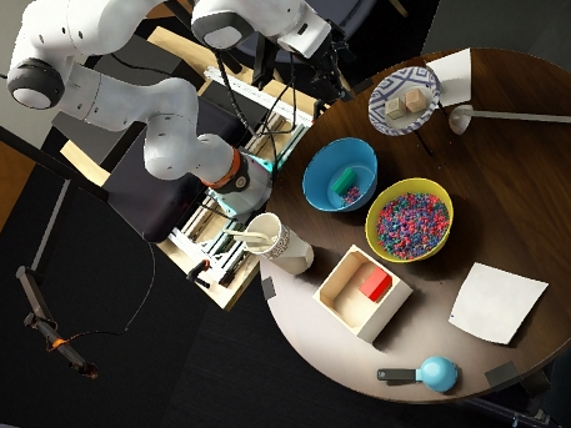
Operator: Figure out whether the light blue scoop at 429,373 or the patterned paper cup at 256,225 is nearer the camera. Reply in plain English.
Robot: The patterned paper cup at 256,225 and the light blue scoop at 429,373 differ in depth, and the closer of them is the light blue scoop.
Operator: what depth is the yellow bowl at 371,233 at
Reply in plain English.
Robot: Measured from the camera, the yellow bowl at 371,233 is 1.26 m away.
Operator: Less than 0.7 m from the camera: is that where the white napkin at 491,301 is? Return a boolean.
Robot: False
